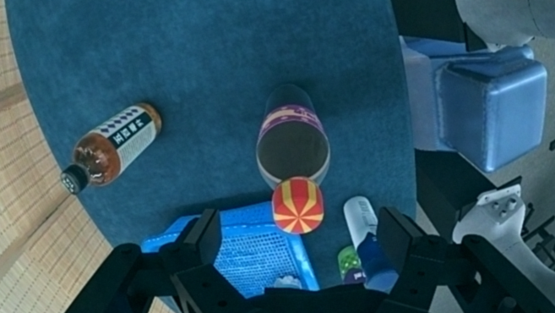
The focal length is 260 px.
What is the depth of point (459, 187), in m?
0.514
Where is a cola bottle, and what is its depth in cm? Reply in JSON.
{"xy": [304, 140], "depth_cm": 18.8}
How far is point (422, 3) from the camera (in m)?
0.408
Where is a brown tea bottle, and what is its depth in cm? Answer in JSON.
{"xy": [139, 131], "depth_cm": 30.7}
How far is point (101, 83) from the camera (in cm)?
35.6
